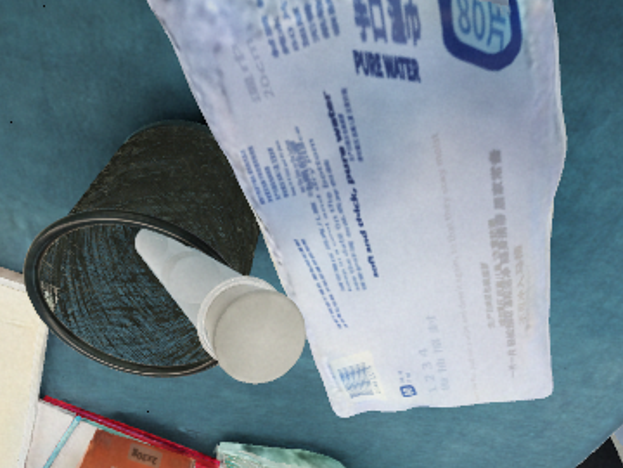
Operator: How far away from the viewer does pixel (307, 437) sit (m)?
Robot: 0.419
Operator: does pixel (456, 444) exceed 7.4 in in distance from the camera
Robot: yes
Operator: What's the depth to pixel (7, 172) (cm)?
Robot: 28.9
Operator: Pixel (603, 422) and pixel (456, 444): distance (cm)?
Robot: 12.1
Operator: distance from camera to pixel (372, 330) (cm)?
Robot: 20.1
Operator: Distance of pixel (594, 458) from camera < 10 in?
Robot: no
